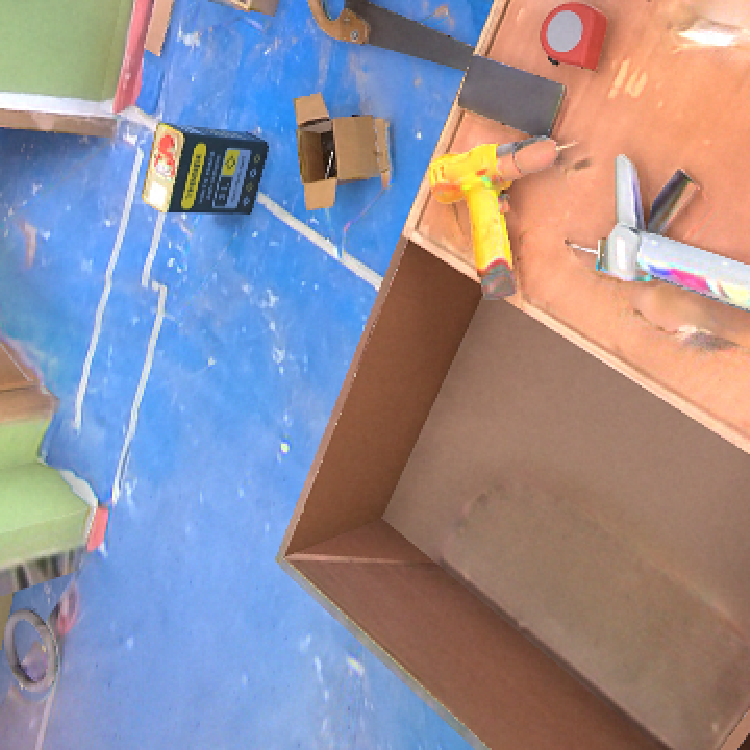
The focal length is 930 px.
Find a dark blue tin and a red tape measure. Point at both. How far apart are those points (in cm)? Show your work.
Dark blue tin: pixel (190, 178), depth: about 189.0 cm
Red tape measure: pixel (584, 36), depth: about 116.6 cm
Offset in the image plane: about 65.8 cm
Depth offset = 189.0 - 116.6 = 72.4 cm
Total distance = sqrt(offset in the image plane^2 + depth offset^2) = sqrt(65.8^2 + 72.4^2) = 97.8 cm
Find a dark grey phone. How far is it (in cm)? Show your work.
Location: (536, 117)
Edge pixels: (502, 123), (520, 69)
Size in pixels = sqrt((520 - 502)^2 + (123 - 69)^2) = 57 px
Real size: about 7.4 cm
Distance = focal length * real size / size in pixels = 930 * 7.4 / 57 = 120.7 cm
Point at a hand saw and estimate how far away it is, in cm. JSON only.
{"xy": [355, 23], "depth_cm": 182.1}
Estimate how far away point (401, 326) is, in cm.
155.0
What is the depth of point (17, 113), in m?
2.104
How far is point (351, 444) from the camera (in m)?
1.646
